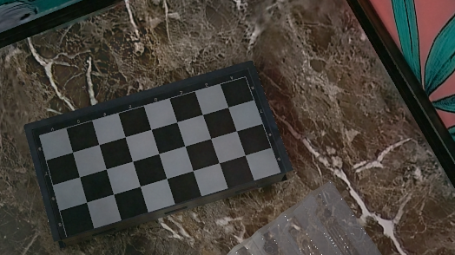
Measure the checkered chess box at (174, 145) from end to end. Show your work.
Physical size ≈ 24.6 cm
Edges: (39, 187), (273, 116)
Apparent size = √((273 − 39)² + (187 − 116)²) = 245 px
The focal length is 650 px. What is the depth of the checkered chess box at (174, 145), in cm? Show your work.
Distance from the camera = focal length × physical size ÷ apparent size = 650 × 24.6 ÷ 245 = 65.3 cm
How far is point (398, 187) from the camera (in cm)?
67.9
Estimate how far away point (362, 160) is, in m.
0.687
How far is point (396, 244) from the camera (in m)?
0.663
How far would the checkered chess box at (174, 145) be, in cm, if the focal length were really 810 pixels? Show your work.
Distance from the camera = focal length × physical size ÷ apparent size = 810 × 24.6 ÷ 245 = 81.3 cm
